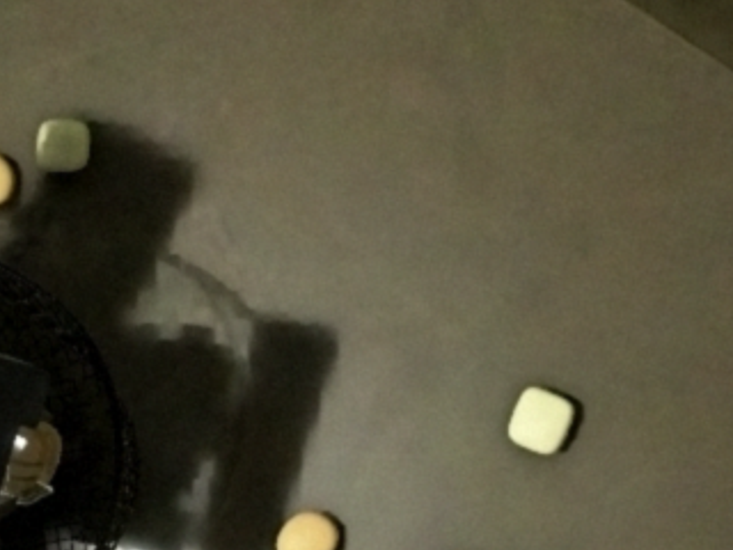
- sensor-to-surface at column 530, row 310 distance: 0.723 m.
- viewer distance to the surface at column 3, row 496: 0.719 m.
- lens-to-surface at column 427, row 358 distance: 0.728 m.
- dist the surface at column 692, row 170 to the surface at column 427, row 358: 0.135 m.
